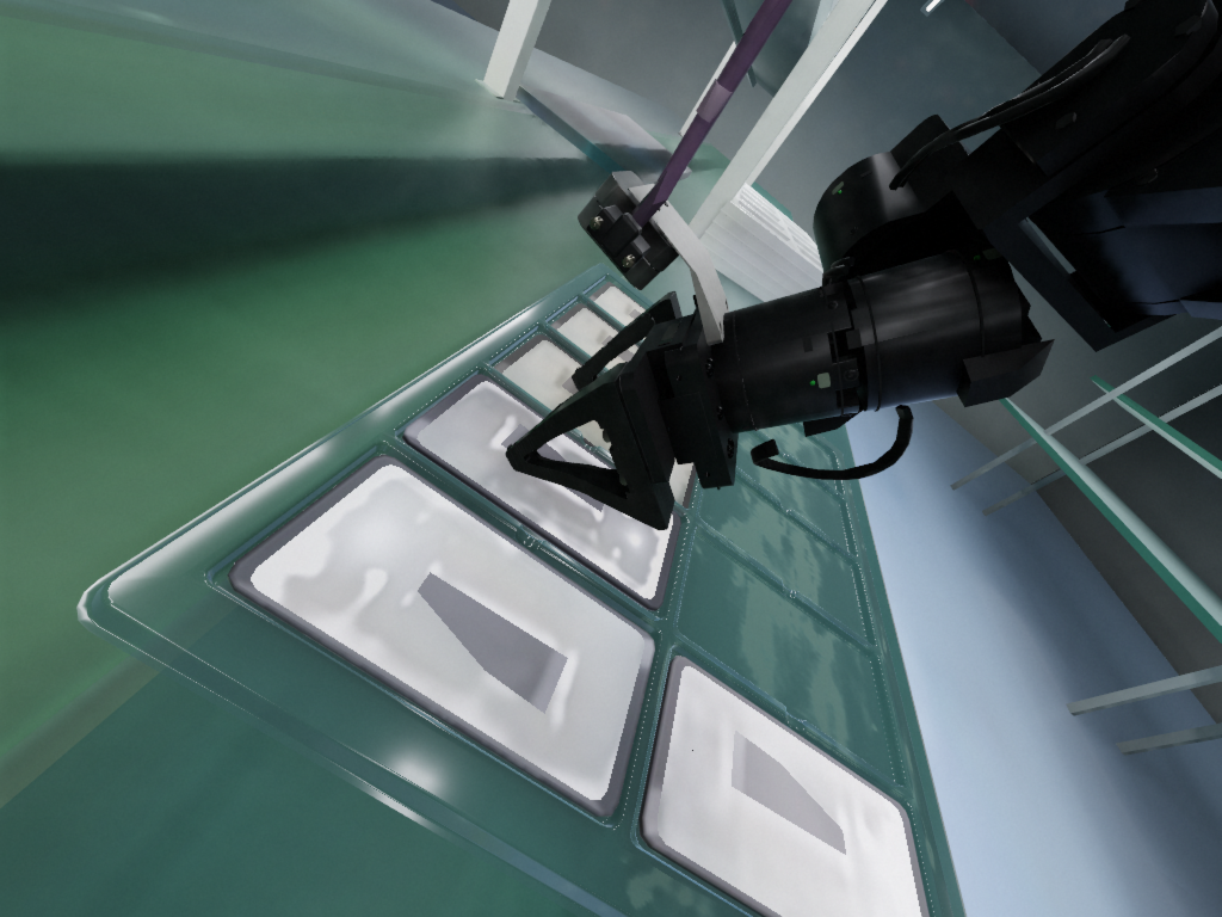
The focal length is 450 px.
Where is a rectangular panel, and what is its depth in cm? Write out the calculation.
Location: (555, 642)
Endpoints: (298, 514), (637, 726)
Span in the image = √((637 − 298)² + (726 − 514)²) = 400 px
Actual span ≈ 17.3 cm
Distance from the camera = focal length × actual span / span in the image = 450 × 17.3 / 400 = 19.5 cm
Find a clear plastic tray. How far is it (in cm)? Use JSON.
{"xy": [757, 557], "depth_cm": 35.1}
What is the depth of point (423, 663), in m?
0.176
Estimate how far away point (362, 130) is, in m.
0.453
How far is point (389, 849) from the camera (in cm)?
14.5
